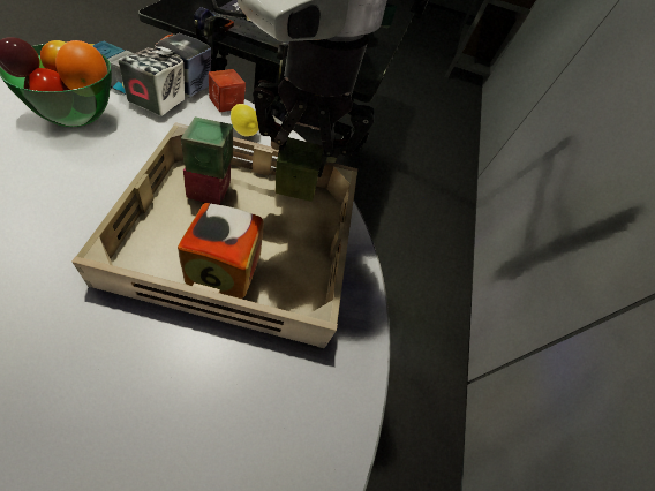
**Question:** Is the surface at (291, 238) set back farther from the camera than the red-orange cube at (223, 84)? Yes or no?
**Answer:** No.

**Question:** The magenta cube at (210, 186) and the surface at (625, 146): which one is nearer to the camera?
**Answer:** magenta cube at (210, 186)

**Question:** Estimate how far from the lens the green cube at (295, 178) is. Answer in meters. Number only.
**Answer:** 0.426

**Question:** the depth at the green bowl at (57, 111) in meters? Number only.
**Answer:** 0.461

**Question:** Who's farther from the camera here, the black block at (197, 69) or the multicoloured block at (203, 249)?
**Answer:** black block

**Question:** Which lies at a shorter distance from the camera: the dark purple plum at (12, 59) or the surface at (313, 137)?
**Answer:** dark purple plum at (12, 59)

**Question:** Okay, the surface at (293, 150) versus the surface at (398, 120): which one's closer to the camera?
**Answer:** surface at (293, 150)

